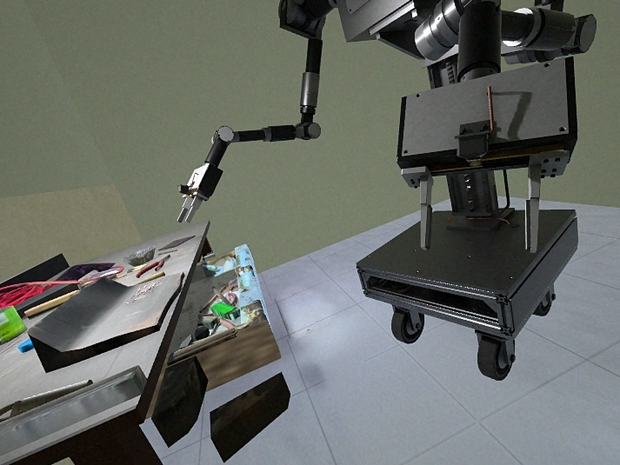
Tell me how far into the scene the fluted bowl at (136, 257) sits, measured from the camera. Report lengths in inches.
31.8
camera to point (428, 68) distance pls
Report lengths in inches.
39.1
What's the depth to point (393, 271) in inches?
37.9
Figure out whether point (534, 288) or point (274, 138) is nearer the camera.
point (534, 288)
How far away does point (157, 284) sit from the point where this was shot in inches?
21.5
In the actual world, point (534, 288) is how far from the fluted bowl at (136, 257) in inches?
41.2
